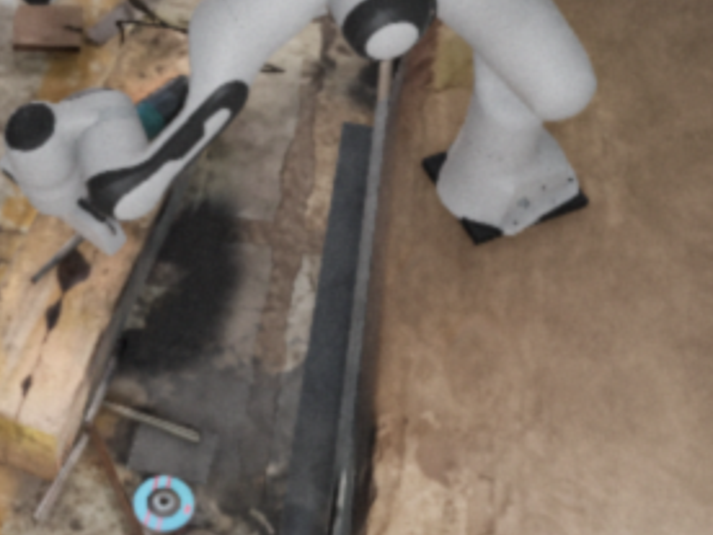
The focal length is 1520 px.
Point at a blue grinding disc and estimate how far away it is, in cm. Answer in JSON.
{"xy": [174, 520], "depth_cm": 211.9}
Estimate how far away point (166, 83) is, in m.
2.385
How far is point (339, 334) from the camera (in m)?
2.335
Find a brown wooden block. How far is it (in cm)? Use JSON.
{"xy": [52, 27], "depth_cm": 268.0}
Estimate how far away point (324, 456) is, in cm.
220.0
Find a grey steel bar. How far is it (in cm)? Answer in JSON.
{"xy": [326, 345], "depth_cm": 232.1}
